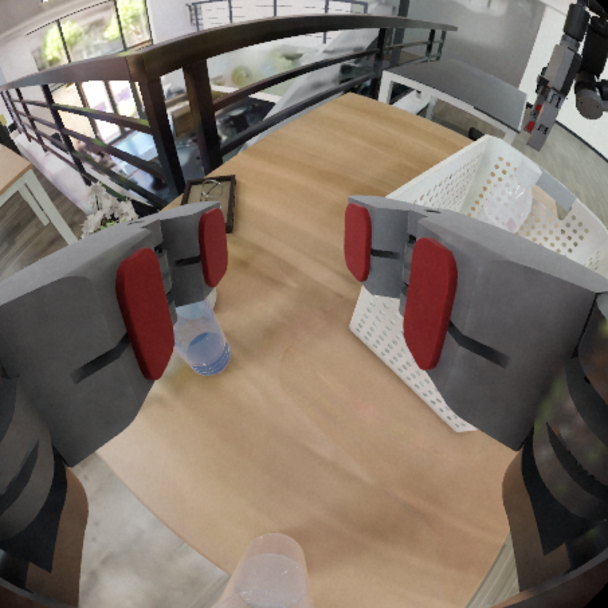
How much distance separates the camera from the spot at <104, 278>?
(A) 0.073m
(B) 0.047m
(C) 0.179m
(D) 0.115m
B
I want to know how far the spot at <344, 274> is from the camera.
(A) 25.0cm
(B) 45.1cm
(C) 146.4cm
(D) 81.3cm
B
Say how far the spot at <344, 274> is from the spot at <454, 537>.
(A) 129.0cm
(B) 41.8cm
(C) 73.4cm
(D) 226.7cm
B
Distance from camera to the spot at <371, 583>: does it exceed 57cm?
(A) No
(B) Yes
A
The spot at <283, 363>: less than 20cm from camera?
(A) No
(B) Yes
A
